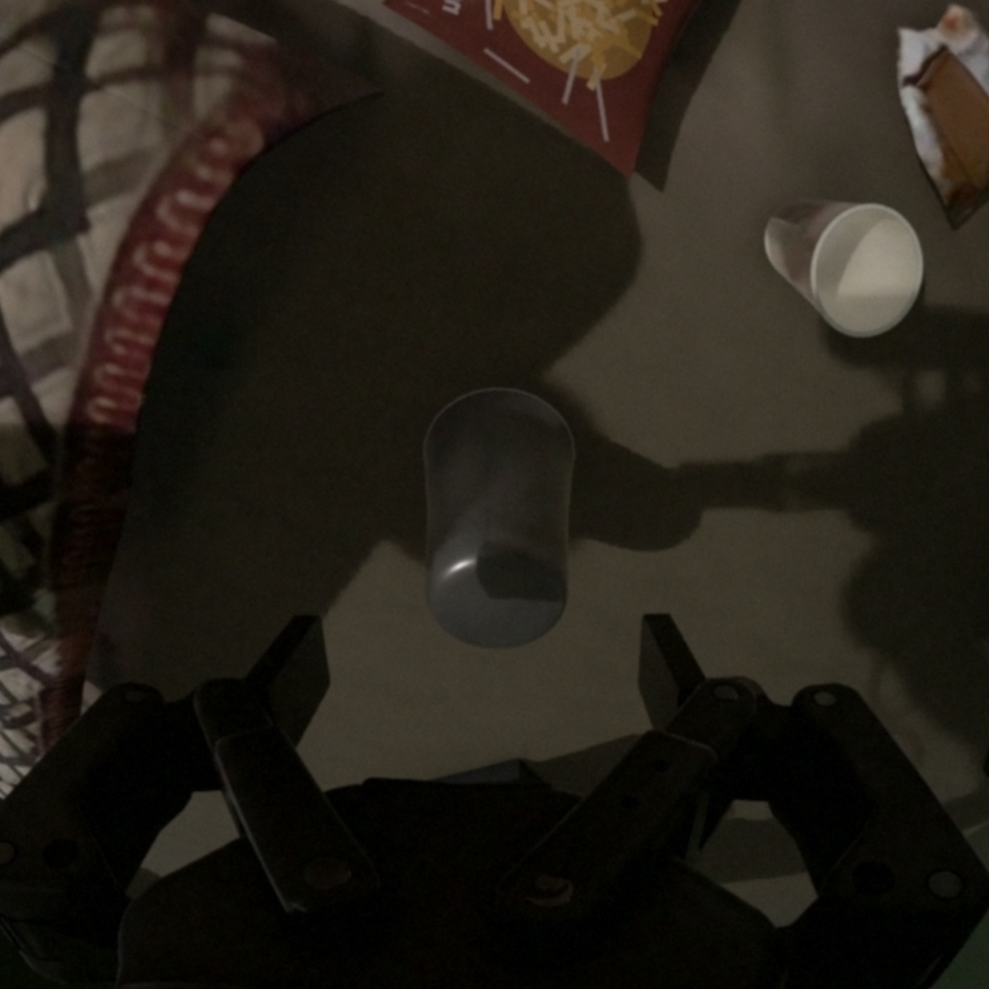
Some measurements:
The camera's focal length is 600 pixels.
Which is closer to the hand's fingertips, the grey cylinder or the snack packet at column 591, row 31? -> the grey cylinder
Which is closer to the hand's fingertips, the wrapped snack at column 960, row 81 or the point at column 579, row 69? -> the point at column 579, row 69
Can you tell me the distance from the gripper's fingers to the point at column 499, row 541? -> 5.1 centimetres
